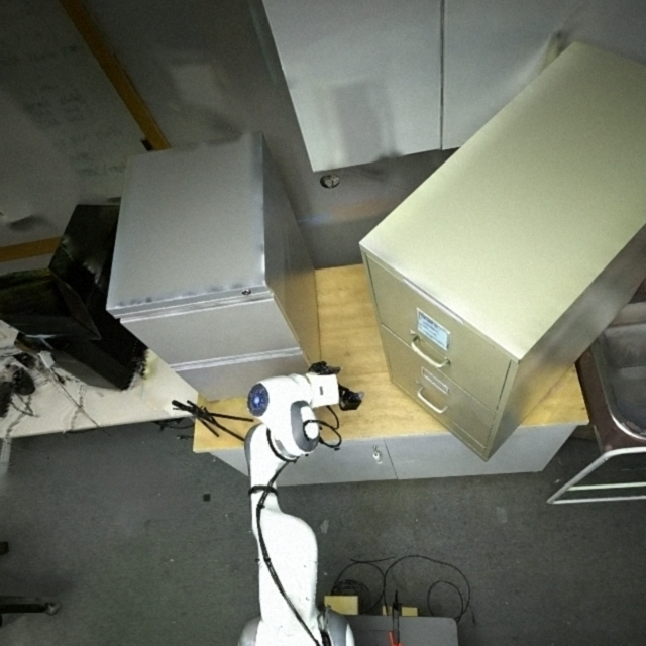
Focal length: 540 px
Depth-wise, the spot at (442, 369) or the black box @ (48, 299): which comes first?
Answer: spot at (442, 369)
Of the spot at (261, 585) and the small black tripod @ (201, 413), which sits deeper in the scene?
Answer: small black tripod @ (201, 413)
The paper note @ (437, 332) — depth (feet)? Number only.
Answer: 3.6
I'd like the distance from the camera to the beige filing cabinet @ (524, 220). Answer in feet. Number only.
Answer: 3.4
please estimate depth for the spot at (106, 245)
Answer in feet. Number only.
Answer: 6.5
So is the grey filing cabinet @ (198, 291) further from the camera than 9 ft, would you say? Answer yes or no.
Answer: no
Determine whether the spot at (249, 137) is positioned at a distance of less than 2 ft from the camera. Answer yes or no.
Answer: no
